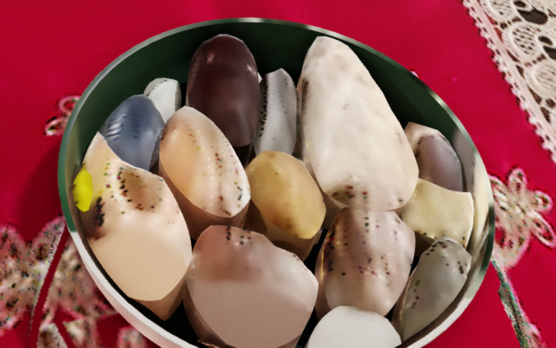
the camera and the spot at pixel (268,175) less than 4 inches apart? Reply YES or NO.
NO
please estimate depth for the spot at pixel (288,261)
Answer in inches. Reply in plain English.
That's 7.3 inches.
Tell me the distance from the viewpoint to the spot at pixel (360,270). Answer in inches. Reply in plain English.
Approximately 7.5 inches.
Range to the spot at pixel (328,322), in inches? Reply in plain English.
Approximately 7.0 inches.
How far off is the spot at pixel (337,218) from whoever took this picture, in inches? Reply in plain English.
Around 8.0 inches.
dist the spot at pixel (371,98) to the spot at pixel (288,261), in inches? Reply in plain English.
That's roughly 2.9 inches.
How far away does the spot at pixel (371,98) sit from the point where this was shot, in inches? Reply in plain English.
I'd estimate 9.0 inches.
